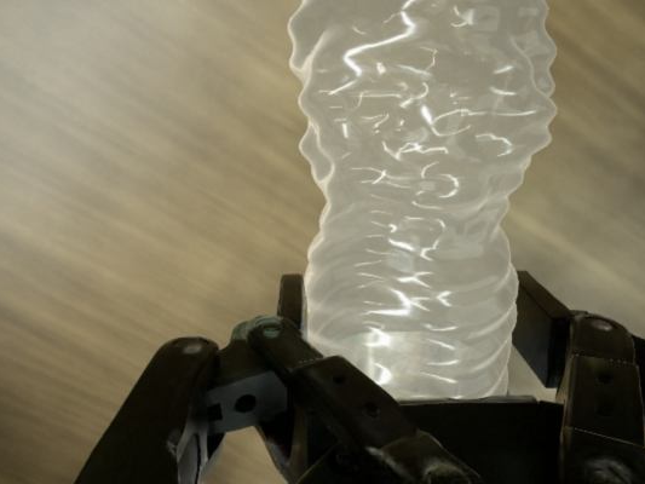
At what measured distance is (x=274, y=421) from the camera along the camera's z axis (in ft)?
0.388

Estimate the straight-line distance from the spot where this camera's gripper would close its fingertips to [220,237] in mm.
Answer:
69

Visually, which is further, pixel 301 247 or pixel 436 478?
pixel 301 247

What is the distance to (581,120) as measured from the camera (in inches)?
6.85

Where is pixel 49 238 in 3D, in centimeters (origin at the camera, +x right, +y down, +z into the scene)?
(-10.3, -0.1, 18.5)

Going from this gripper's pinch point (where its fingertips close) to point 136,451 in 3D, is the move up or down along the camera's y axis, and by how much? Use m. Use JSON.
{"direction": "down", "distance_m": 0.019}

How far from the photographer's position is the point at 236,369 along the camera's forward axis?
4.59 inches

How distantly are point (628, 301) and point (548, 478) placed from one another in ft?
0.480

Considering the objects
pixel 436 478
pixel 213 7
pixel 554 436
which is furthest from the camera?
pixel 213 7

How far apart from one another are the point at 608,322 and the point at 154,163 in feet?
0.493

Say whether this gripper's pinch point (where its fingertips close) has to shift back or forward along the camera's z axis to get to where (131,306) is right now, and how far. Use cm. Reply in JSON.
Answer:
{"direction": "forward", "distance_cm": 2.2}

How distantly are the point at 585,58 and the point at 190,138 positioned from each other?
0.456 ft

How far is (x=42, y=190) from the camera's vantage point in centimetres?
17.8

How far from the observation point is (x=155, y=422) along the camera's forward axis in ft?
0.292

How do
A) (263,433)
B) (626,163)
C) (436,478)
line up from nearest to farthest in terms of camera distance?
1. (436,478)
2. (263,433)
3. (626,163)

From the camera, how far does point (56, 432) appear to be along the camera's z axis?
21.5 cm

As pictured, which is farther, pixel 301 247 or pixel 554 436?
pixel 301 247

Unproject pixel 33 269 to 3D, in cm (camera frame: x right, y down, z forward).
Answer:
(-11.1, 1.0, 18.9)

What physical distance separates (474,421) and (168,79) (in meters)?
0.141

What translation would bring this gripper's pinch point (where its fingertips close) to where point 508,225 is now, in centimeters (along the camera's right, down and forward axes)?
(4.4, -2.3, 1.4)

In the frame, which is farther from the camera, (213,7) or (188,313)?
(188,313)

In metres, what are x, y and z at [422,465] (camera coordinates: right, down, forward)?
(0.015, 0.034, 0.074)

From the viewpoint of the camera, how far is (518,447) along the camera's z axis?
0.088m

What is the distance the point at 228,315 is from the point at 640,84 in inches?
6.82

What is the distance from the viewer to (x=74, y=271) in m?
0.189

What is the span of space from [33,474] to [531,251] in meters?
0.238

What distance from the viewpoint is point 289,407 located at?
0.123 metres
